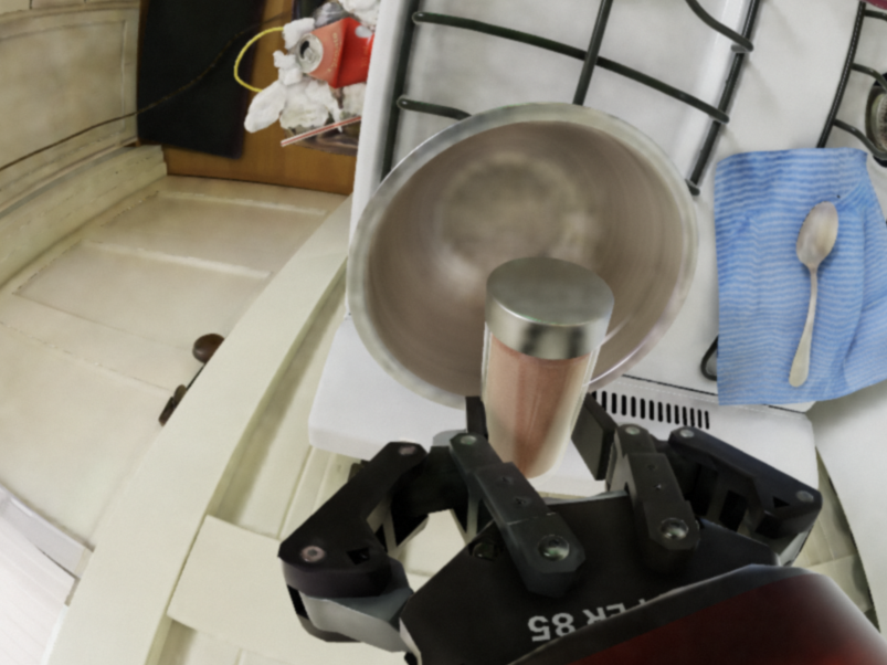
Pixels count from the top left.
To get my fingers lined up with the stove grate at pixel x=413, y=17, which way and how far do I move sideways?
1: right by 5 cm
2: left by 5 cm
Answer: 2
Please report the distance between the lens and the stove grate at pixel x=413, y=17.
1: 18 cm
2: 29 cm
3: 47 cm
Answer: 1
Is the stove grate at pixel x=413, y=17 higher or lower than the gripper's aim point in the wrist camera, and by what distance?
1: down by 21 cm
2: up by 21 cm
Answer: 2
